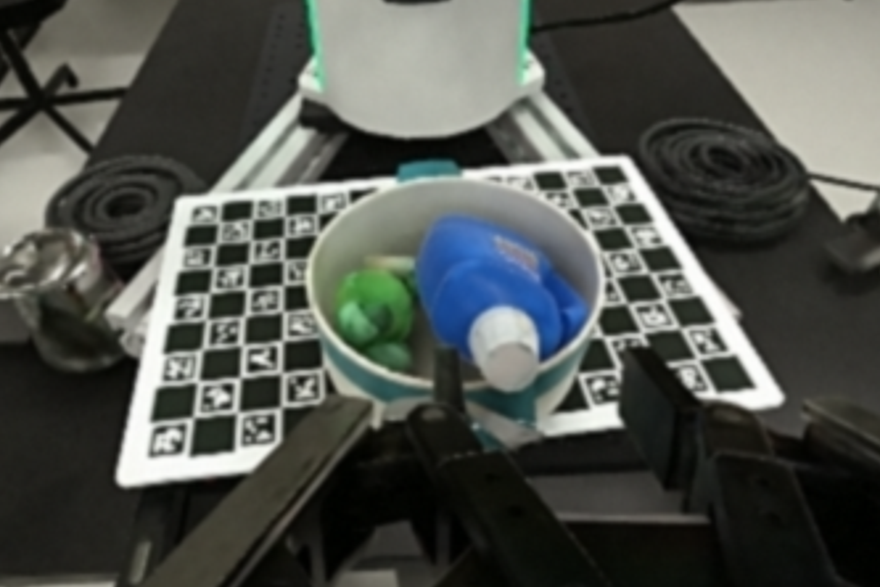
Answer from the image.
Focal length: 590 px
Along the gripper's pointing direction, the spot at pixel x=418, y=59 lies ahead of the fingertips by 26 cm.
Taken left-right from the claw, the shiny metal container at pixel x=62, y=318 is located 24 cm left.
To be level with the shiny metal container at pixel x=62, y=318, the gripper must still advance 15 cm.
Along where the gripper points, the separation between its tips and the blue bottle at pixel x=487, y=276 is 6 cm.
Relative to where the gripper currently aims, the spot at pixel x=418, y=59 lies 4 cm left and 10 cm up.
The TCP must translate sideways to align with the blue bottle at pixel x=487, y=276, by 1 cm left.
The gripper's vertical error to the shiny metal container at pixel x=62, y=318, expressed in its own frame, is 4 cm down.
